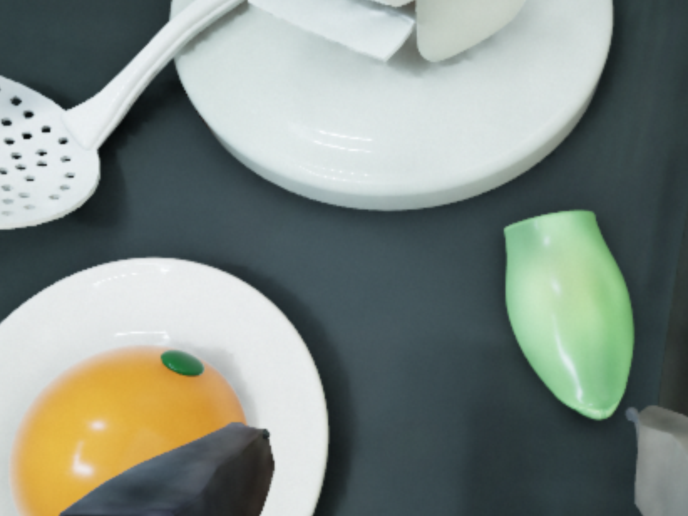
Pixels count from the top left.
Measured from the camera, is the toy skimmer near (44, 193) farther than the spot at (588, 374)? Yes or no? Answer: yes
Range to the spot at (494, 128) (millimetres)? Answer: From where the picture was taken, the spot at (494, 128) is about 177 millimeters away.
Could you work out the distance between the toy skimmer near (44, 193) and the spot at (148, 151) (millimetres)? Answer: The actual distance between the toy skimmer near (44, 193) and the spot at (148, 151) is close to 33 millimeters.
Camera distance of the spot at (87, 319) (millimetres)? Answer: From the viewpoint of this photo, the spot at (87, 319) is 180 millimeters away.
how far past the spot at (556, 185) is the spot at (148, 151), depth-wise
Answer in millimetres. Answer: Compared with the spot at (556, 185), the spot at (148, 151) is farther from the lens by 27 millimeters.
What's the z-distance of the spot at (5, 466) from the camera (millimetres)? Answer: The spot at (5, 466) is at a depth of 169 millimeters.
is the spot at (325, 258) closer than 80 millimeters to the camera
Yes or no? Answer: no
